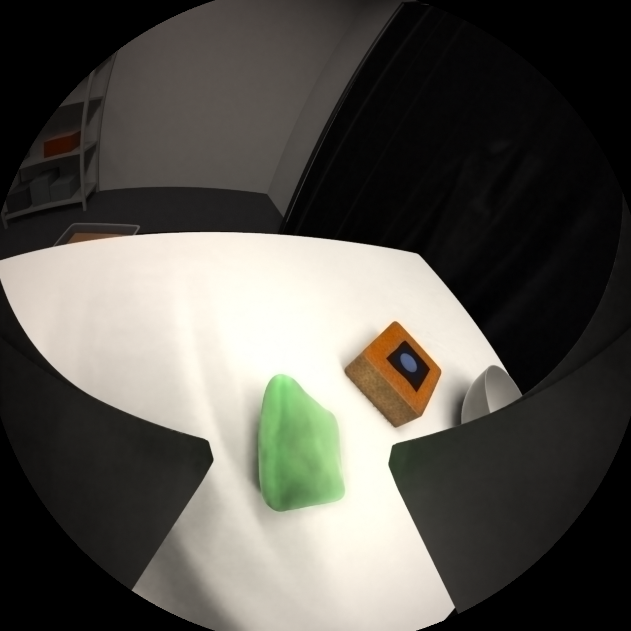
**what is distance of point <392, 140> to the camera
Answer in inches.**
32.0 inches

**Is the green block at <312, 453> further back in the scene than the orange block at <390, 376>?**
no

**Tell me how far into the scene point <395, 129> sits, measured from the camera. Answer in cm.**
79.5 centimetres

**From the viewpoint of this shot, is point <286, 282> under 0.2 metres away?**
no

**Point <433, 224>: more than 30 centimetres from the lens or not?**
yes

